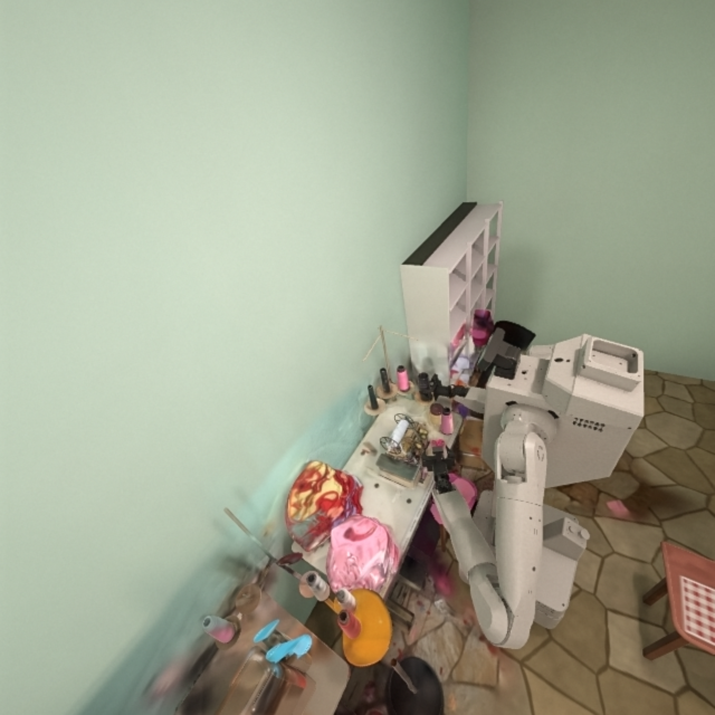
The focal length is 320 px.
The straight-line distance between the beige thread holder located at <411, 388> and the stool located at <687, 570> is 1.42 metres.
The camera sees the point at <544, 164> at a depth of 2.27 metres.
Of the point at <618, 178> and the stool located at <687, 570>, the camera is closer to the stool located at <687, 570>.
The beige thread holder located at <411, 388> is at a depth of 1.91 metres.
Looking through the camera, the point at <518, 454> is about 0.90 metres away.
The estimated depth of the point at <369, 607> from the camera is 1.16 metres.
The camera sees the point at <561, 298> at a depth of 2.78 metres.
